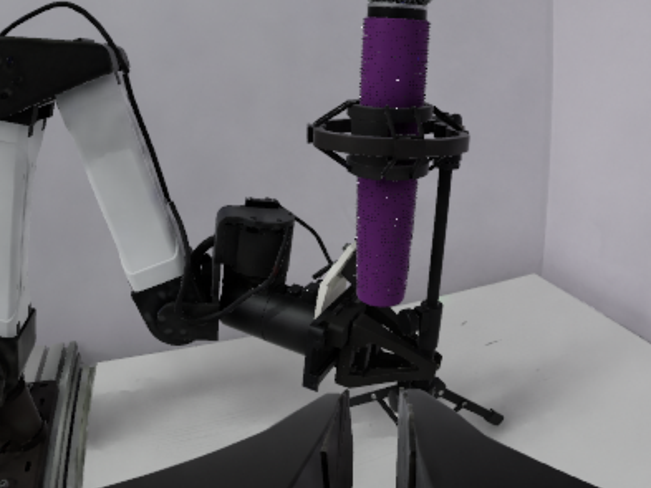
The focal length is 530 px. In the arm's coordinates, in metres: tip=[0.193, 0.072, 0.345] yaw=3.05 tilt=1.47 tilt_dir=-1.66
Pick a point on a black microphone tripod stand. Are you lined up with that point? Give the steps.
Black microphone tripod stand: at (370, 128)
Spot straight below the gripper: below the image
Offset right in the image ≈ -0.007 m
Offset up in the image ≈ 0.222 m
Image right, in the arm's axes = (cos(yaw), sin(yaw)) = (cos(3.05), sin(3.05)) = (-0.996, 0.091)
Image up, in the arm's axes = (-sin(yaw), cos(yaw)) = (-0.091, -0.996)
Move = offset right * image right + offset up * image up = -0.007 * (-0.996, 0.091) + 0.222 * (-0.091, -0.996) = (-0.013, -0.222) m
New position = tip + move = (0.193, 0.072) + (-0.013, -0.222) = (0.180, -0.150) m
Distance to move = sqrt((-0.013)^2 + (-0.222)^2) = 0.222 m
Lined up (within 0.02 m)? 0.222 >= 0.02, so no
